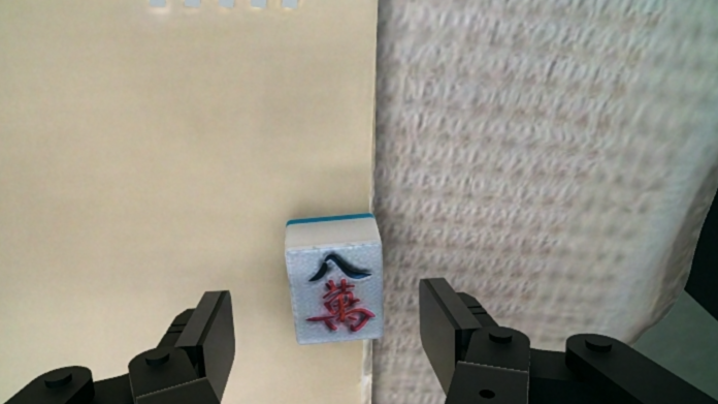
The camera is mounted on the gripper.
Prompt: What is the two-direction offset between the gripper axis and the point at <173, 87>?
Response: 5cm to the left and 7cm up

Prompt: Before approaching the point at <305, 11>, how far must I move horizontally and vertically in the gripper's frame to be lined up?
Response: 1cm to the left and 9cm up

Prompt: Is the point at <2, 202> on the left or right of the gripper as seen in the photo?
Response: Left

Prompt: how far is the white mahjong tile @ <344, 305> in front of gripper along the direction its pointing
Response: 2cm

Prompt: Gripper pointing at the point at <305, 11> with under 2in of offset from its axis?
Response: No

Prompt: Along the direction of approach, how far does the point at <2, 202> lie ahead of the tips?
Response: 3cm

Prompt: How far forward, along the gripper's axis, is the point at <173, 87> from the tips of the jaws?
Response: 2cm

